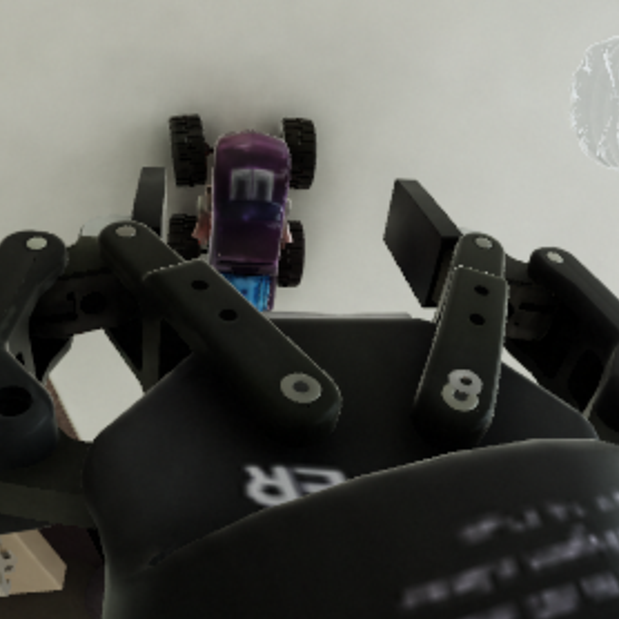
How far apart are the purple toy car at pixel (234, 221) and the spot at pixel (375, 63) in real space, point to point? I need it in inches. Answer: 3.6 in.
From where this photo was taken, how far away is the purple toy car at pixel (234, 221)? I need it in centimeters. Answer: 17.9 cm.
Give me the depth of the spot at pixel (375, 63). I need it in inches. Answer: 8.3 in.
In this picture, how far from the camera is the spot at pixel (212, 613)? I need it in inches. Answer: 1.6 in.
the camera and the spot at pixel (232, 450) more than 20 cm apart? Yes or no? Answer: No.
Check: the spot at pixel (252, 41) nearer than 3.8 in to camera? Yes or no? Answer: No.
